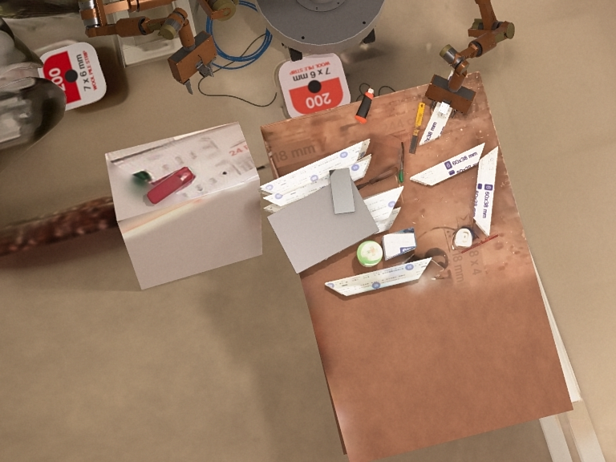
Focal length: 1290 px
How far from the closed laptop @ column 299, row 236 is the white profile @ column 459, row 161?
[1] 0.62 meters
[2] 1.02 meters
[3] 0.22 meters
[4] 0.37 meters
1
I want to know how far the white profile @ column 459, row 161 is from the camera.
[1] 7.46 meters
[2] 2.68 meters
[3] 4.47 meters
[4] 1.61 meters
3
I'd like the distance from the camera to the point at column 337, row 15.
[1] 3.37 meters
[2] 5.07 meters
2
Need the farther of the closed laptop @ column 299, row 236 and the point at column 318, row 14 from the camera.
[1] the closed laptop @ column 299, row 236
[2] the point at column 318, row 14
2
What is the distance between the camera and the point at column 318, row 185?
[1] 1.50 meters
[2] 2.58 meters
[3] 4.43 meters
3
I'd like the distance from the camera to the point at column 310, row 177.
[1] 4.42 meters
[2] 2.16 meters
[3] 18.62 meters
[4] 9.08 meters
1
